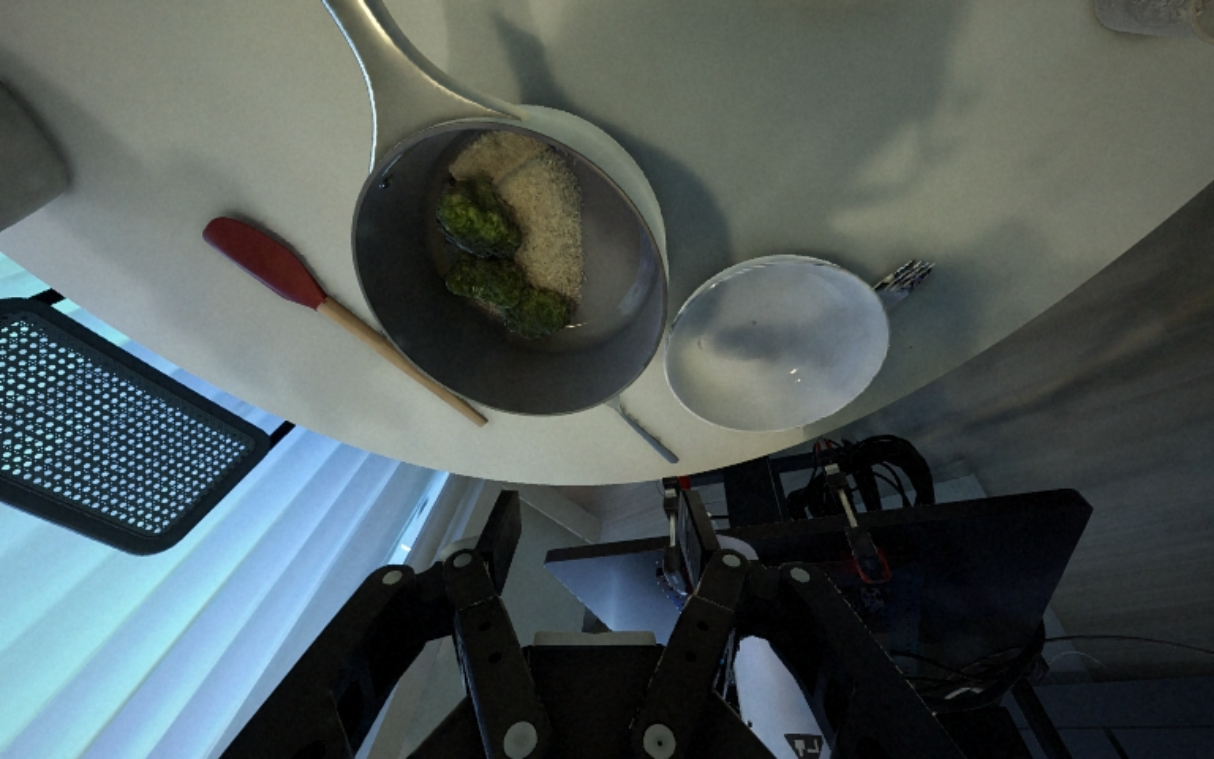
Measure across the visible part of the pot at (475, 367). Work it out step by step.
Actual size ≈ 17.4 cm
Opposite edges: (352, 218), (648, 183)
Size in pixels = √((648 - 352)² + (218 - 183)²) = 298 px
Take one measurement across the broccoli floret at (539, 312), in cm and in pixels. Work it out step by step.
Actual size ≈ 5.0 cm
Opposite edges: (520, 334), (558, 292)
Size in pixels = √((558 - 520)² + (334 - 292)²) = 57 px
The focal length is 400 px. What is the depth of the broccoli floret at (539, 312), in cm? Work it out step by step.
Distance from the camera = focal length · actual size / size in pixels = 400 · 5.0 / 57 = 35.1 cm
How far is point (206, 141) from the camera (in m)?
0.328
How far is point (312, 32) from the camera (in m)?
0.273
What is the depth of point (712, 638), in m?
0.093
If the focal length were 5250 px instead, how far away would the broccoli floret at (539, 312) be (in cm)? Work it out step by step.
Distance from the camera = focal length · actual size / size in pixels = 5250 · 5.0 / 57 = 460.5 cm
